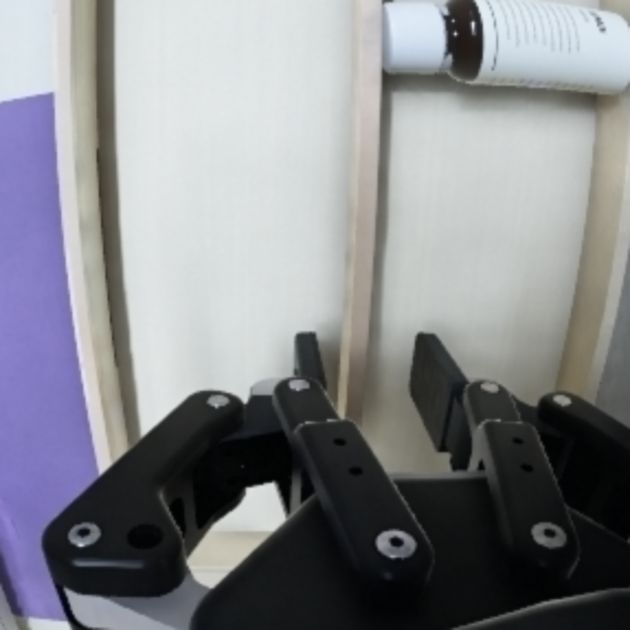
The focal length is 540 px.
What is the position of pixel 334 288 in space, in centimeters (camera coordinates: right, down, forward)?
(0.7, -0.9, 18.4)

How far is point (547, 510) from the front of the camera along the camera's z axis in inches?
3.12

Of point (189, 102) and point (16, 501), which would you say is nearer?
point (189, 102)

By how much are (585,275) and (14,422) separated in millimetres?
232

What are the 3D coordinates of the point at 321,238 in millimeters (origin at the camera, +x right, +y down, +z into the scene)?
(2, -25, 178)

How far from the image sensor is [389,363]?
0.196m

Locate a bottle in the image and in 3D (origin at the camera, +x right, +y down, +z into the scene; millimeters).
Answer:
(595, 40), at (82, -82, 131)

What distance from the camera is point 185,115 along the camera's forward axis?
0.160 meters

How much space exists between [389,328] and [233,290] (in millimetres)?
56

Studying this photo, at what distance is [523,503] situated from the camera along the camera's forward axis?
0.081 m

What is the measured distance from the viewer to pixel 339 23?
15.3 centimetres

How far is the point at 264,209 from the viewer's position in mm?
173

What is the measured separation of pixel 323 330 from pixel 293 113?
2.93 inches

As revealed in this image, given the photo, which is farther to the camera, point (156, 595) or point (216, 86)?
point (216, 86)

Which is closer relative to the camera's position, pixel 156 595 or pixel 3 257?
pixel 156 595

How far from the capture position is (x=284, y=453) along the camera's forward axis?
122 millimetres

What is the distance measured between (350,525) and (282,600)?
0.015 metres

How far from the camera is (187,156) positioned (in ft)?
0.542
